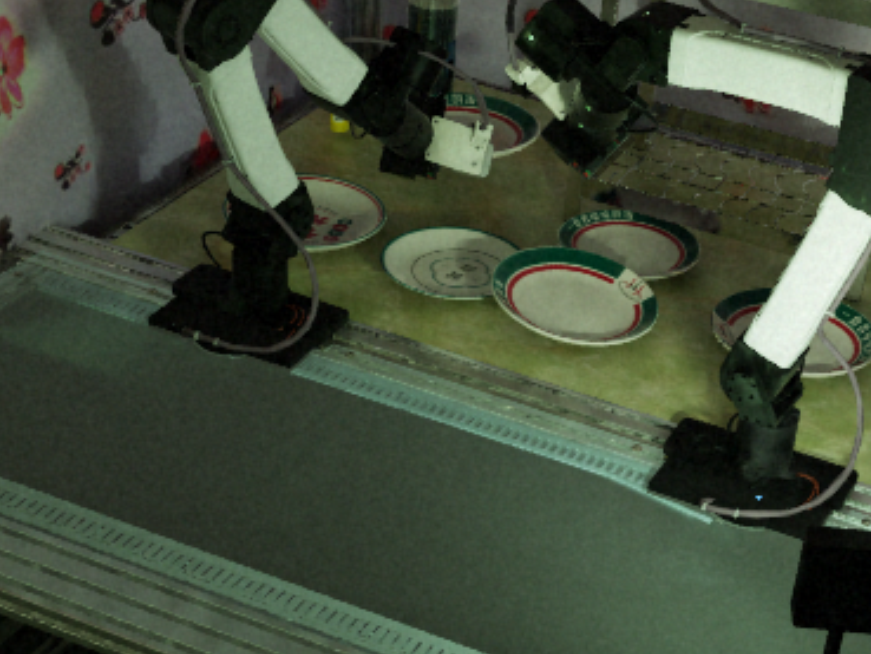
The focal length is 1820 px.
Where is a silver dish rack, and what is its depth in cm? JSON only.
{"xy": [645, 206], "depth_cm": 228.3}
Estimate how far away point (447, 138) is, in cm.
215.7
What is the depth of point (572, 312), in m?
2.127
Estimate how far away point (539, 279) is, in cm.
216.7
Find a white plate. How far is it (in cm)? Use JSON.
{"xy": [603, 305], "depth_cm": 215.3}
